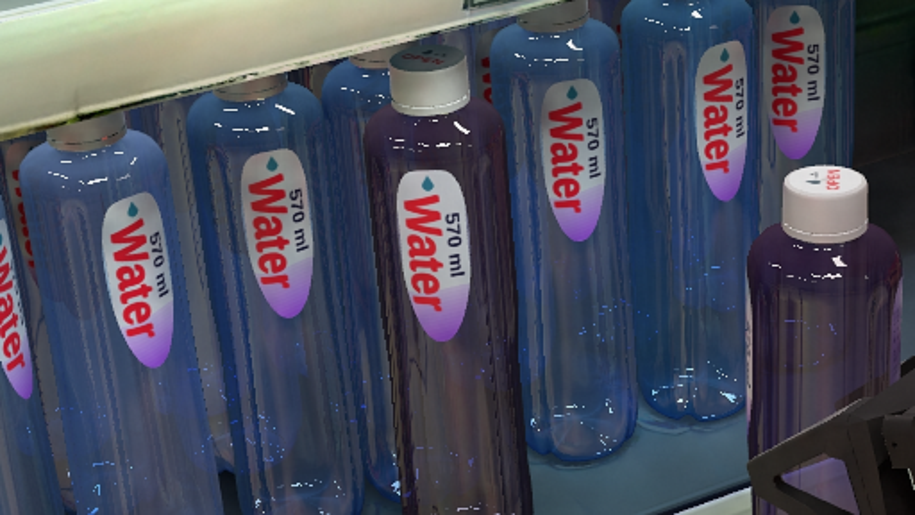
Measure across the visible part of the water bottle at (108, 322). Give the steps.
Real size ~ 6.0 cm
Edges: (46, 333), (189, 310)
Size in the image = sqrt((189 - 46)**2 + (333 - 310)**2) = 145 px
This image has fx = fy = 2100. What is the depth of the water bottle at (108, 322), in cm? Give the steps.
Depth = focal length * real size / size in the image = 2100 * 6.0 / 145 = 86.9 cm
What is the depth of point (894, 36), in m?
1.26
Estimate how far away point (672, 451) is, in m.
1.01
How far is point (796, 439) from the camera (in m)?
0.80
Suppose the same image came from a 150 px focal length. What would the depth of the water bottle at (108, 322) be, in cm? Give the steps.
Depth = focal length * real size / size in the image = 150 * 6.0 / 145 = 6.2 cm
